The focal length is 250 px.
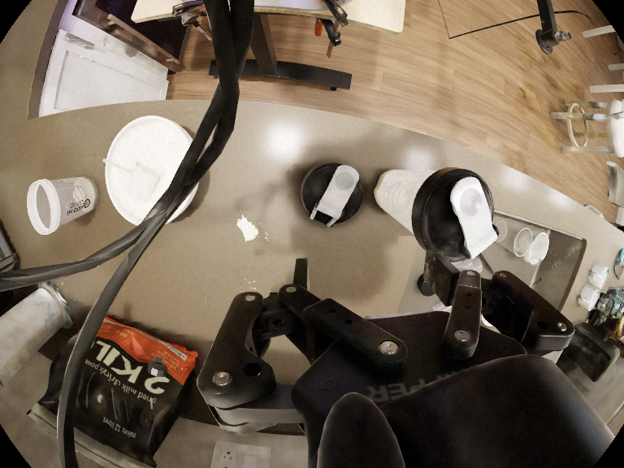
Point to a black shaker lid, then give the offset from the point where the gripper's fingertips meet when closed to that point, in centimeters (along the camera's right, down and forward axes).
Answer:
(332,193), offset (-0.8, -7.4, 17.5)

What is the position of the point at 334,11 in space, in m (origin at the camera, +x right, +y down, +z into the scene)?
(0.047, -0.463, 0.379)

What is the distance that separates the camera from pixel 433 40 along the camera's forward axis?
106.9 centimetres

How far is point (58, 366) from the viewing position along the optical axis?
0.26m

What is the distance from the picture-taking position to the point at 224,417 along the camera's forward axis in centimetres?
6.1

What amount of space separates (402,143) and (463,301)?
348 millimetres

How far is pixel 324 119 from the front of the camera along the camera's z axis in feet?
1.17

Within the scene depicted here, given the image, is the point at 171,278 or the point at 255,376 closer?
the point at 255,376

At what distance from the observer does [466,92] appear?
1.17 metres

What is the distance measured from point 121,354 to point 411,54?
5.693 feet

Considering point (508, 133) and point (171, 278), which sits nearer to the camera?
point (171, 278)

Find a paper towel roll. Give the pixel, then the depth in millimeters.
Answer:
(37, 313), 325 millimeters

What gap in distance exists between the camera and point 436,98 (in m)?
1.19

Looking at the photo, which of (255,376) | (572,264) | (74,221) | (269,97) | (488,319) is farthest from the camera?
(269,97)

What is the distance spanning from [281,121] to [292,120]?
0.02m

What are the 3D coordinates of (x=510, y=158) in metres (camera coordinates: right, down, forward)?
(1.372, -0.525, 1.303)

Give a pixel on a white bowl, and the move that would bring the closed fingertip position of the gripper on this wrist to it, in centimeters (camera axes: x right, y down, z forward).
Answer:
(153, 118), offset (-25.5, -17.9, 10.7)

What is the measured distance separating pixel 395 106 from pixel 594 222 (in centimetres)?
110.4

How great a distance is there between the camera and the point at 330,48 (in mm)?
553

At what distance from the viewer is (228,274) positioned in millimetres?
422

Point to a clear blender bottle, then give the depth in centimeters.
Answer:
(392, 188), 31.3 centimeters
